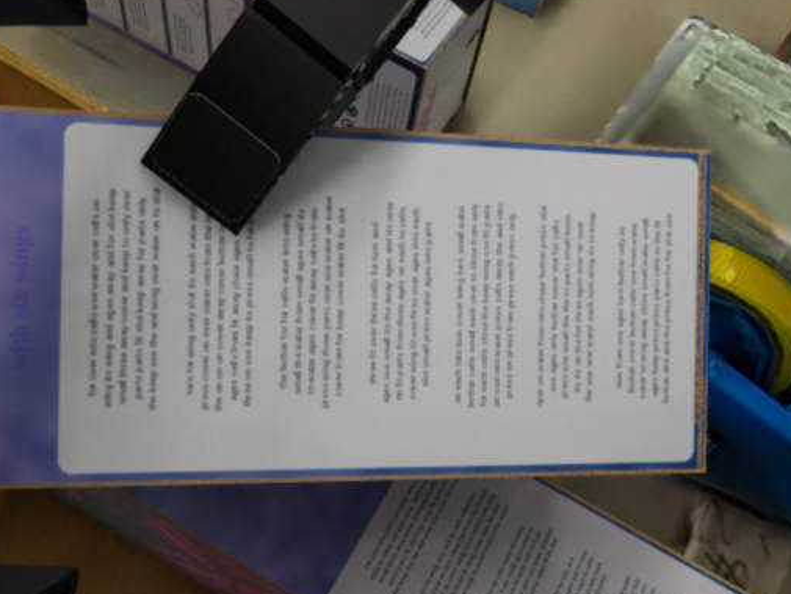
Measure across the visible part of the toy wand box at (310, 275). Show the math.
True span ~ 8.2 cm
Opposite edges: (310, 137), (310, 482)
Span in pixels = 482 - 137 = 345 px
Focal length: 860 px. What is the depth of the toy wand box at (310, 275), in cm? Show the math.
Distance = focal length * true span / span in pixels = 860 * 8.2 / 345 = 20.4 cm
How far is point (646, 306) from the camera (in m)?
0.223
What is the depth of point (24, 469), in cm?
19.2
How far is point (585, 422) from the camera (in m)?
0.220
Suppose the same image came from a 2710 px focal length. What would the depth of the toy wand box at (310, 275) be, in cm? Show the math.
Distance = focal length * true span / span in pixels = 2710 * 8.2 / 345 = 64.4 cm
